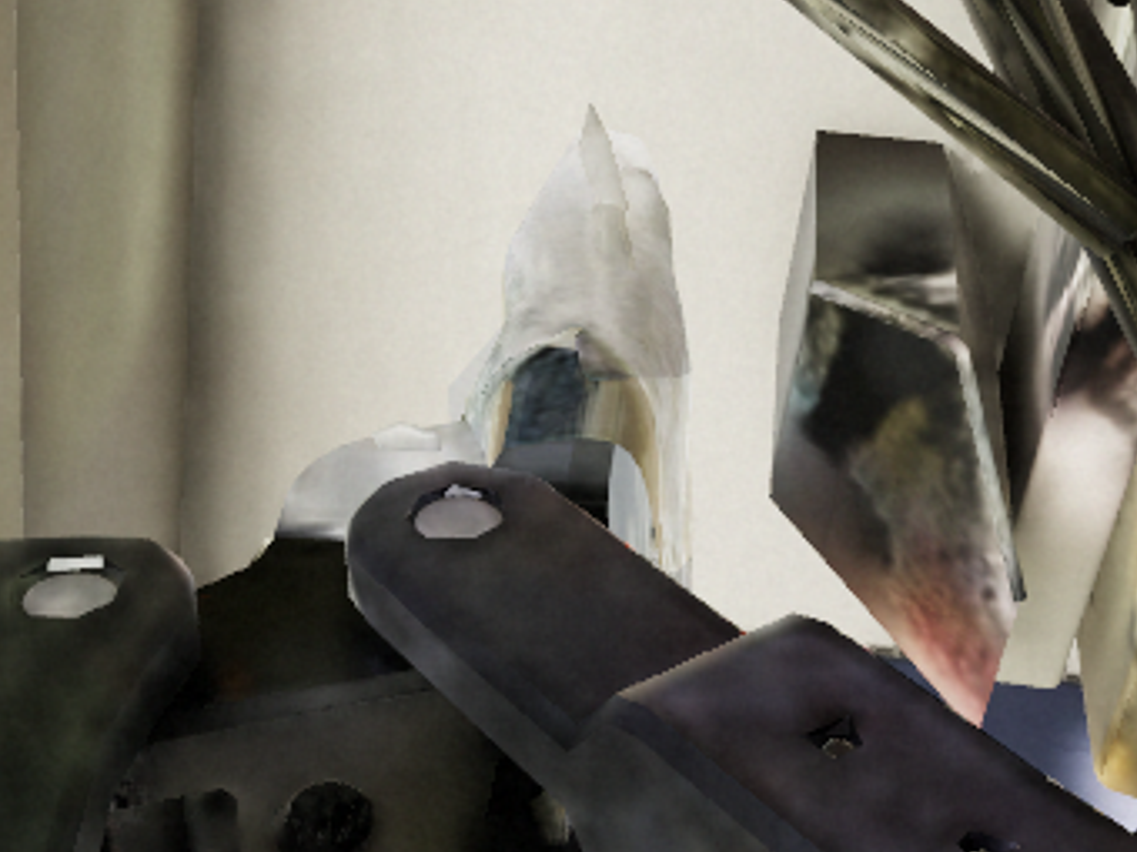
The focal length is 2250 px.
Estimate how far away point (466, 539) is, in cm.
11.3
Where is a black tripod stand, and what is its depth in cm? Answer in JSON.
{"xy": [1061, 61], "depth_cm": 33.1}
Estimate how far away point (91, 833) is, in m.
0.098
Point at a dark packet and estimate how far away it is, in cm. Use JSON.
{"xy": [871, 355], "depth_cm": 45.7}
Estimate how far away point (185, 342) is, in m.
0.552
